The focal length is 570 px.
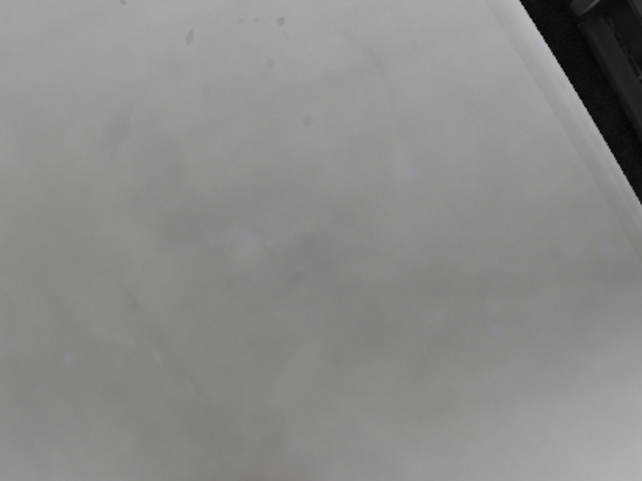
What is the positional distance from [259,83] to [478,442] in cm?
17.3

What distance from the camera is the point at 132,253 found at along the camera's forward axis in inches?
10.06

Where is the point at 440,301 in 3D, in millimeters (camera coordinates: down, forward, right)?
(24, 218, 46)

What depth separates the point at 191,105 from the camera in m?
0.229

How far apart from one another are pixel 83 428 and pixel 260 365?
0.132 meters

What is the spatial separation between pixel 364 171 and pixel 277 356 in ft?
0.295

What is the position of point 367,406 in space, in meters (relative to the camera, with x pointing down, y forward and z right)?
(0.072, 0.239, 0.017)

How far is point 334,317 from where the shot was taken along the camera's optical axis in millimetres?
233

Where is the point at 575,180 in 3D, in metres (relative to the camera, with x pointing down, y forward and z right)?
(-0.020, 0.191, 0.092)

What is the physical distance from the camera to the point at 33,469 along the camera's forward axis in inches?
12.93

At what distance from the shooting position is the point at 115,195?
9.88 inches

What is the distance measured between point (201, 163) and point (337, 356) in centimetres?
9.7

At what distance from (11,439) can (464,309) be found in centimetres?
30.4

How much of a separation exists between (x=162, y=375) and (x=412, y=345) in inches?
4.89

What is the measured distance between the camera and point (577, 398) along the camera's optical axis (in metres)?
0.212

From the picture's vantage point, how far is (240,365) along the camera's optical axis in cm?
25.3

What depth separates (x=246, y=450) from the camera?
0.871ft

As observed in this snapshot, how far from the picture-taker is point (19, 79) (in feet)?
0.839
